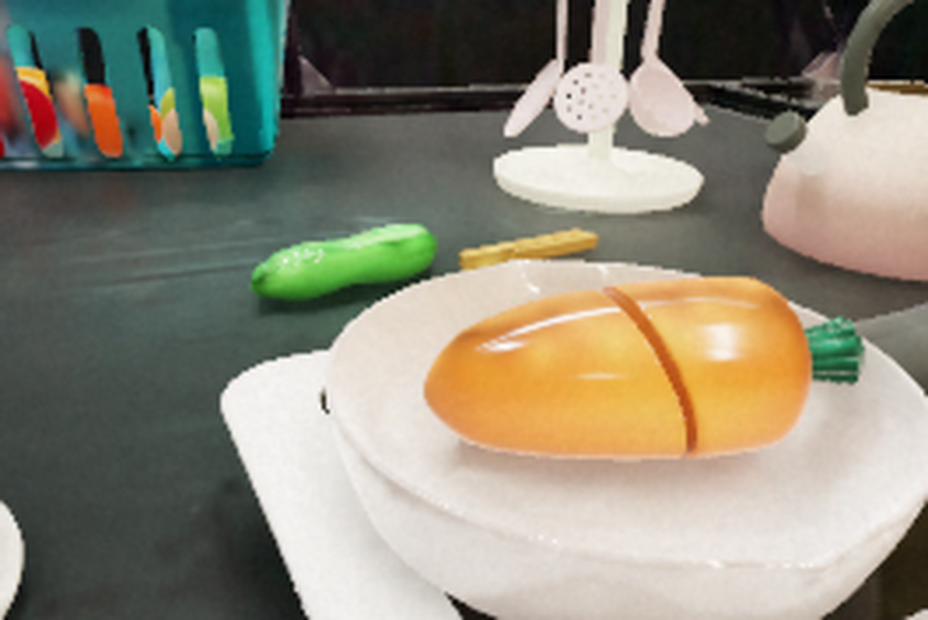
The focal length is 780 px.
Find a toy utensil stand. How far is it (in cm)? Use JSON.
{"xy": [611, 183], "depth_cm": 45.5}
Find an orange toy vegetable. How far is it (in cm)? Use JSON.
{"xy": [733, 345], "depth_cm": 13.4}
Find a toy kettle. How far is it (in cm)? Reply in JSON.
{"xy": [842, 183], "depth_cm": 35.1}
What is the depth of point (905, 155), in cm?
33.7
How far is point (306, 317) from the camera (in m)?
0.294
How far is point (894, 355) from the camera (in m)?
0.160
